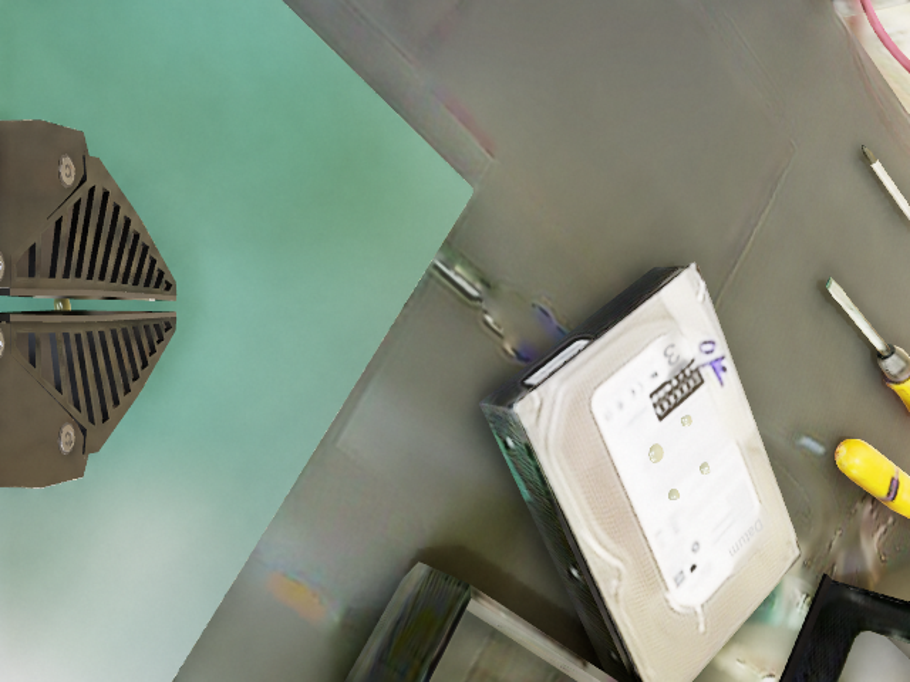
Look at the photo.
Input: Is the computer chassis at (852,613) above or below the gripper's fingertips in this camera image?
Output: below
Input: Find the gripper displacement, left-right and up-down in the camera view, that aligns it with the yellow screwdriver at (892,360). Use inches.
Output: 10.4 right, 1.0 down
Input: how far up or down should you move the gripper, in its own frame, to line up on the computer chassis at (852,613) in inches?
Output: 5.5 down
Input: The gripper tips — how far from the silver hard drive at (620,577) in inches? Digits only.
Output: 7.9
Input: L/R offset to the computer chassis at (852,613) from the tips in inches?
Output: 9.5 right
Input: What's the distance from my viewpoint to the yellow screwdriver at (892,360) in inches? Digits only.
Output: 17.3
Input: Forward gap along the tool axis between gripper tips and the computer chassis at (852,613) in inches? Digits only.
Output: 9.1
